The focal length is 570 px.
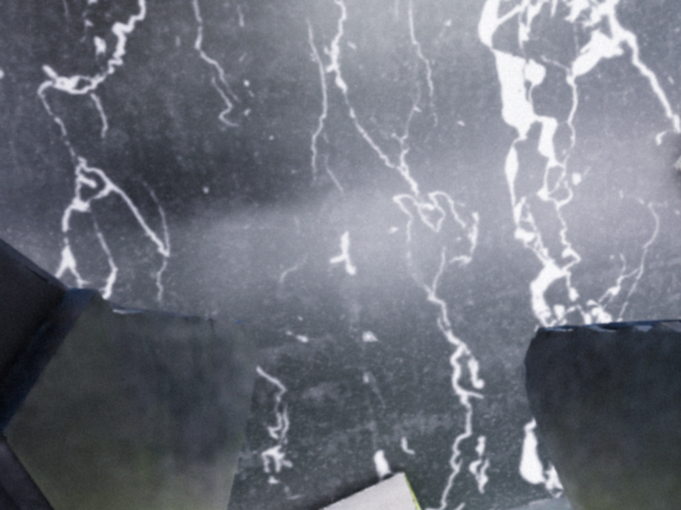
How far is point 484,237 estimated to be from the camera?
8.53 inches

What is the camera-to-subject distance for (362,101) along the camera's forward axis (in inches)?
7.68

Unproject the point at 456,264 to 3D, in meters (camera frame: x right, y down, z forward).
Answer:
(0.044, 0.004, 0.218)

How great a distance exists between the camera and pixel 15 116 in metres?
0.179

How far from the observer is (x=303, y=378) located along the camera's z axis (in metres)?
0.220

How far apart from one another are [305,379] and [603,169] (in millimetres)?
139

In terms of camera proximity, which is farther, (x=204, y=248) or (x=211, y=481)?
(x=204, y=248)

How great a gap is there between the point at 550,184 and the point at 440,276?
54mm

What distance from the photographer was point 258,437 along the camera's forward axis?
224 millimetres

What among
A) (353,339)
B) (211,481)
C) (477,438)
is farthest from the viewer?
(477,438)

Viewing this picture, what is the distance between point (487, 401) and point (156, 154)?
0.531 ft

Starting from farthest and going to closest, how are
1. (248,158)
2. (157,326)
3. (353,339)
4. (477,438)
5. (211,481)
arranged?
1. (477,438)
2. (353,339)
3. (248,158)
4. (211,481)
5. (157,326)

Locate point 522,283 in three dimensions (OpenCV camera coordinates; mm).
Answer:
(72, 11, 225)

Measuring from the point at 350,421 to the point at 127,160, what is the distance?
13.0cm

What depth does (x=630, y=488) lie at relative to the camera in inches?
3.08

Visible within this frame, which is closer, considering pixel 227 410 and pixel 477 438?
pixel 227 410

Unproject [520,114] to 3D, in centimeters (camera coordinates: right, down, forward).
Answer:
(6.5, -5.1, 20.6)

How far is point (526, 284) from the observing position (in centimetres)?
22.5

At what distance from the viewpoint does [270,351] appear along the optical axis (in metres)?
0.215

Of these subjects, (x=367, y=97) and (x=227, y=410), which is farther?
(x=367, y=97)

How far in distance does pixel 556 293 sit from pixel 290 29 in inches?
5.61

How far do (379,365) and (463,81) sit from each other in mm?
110

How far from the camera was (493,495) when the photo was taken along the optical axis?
252 millimetres
